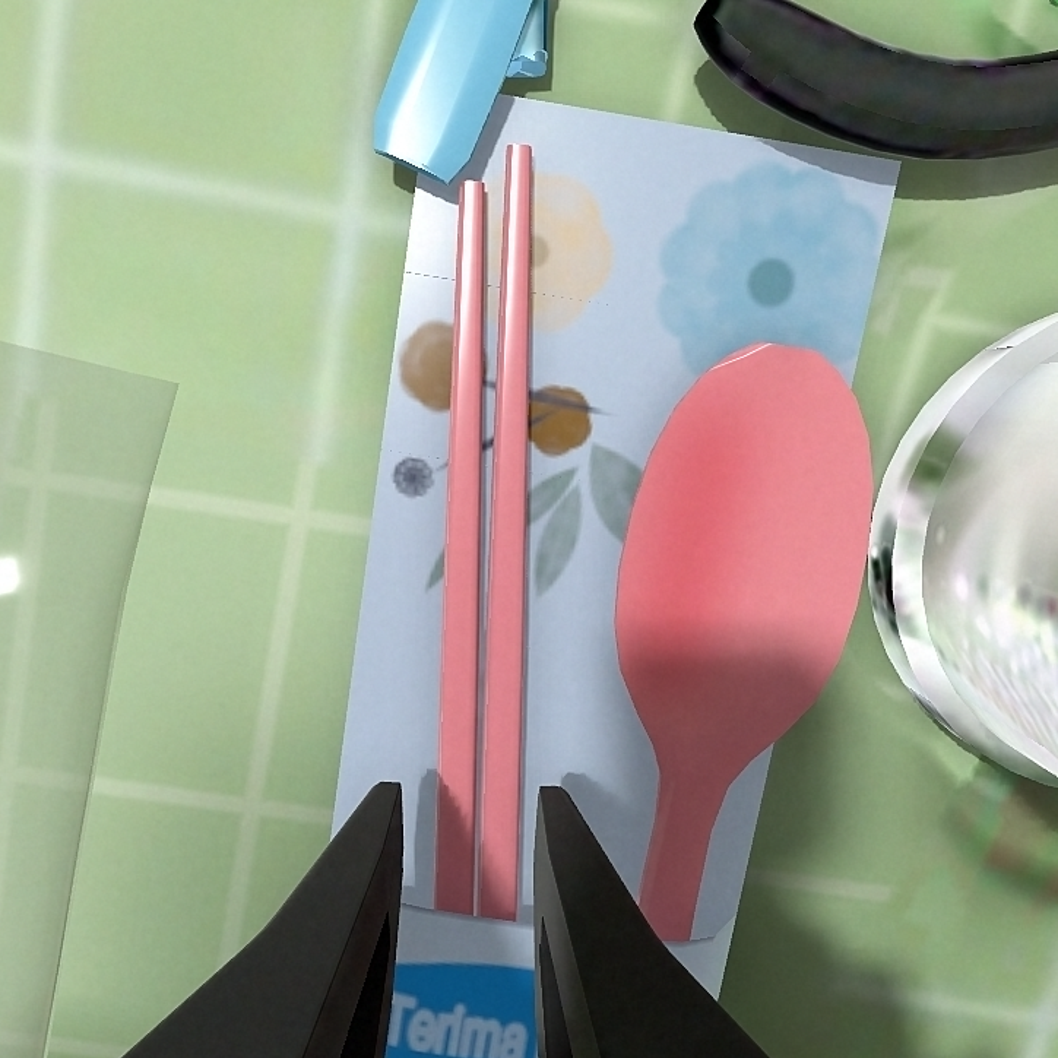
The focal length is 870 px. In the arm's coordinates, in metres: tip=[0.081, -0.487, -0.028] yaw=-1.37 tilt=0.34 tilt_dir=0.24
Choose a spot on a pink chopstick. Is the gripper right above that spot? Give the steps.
Pink chopstick: pixel (506, 478)
Going straight down, the gripper lands at: (472, 777)
Offset right in the picture ~ 0.003 m
Offset up in the picture ~ 0.042 m
Picture right, in the arm's axes = (cos(yaw), sin(yaw)) = (cos(-1.37), sin(-1.37)) = (0.199, -0.980)
Picture up, in the arm's axes = (-sin(yaw), cos(yaw)) = (0.980, 0.199)
Move = offset right * picture right + offset up * picture up = 0.003 * (0.199, -0.980) + 0.042 * (0.980, 0.199) = (0.042, 0.005) m
Goal = tip + move = (0.081, -0.487) + (0.042, 0.005) = (0.123, -0.482) m
Distance to move = sqrt(0.042**2 + 0.005**2) = 0.042 m
Lined up (within 0.02 m)? 0.042 >= 0.02, so no
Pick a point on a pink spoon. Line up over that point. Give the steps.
Pink spoon: pixel (748, 461)
Going straight down, the gripper lands at: (472, 777)
Offset right in the picture ~ 0.036 m
Offset up in the picture ~ 0.046 m
Picture right, in the arm's axes = (cos(yaw), sin(yaw)) = (cos(-1.37), sin(-1.37)) = (0.199, -0.980)
Picture up, in the arm's axes = (-sin(yaw), cos(yaw)) = (0.980, 0.199)
Move = offset right * picture right + offset up * picture up = 0.036 * (0.199, -0.980) + 0.046 * (0.980, 0.199) = (0.052, -0.026) m
Goal = tip + move = (0.081, -0.487) + (0.052, -0.026) = (0.133, -0.513) m
Distance to move = sqrt(0.052**2 + (-0.026)**2) = 0.058 m
Already lined up (within 0.02 m)? 0.058 >= 0.02, so no
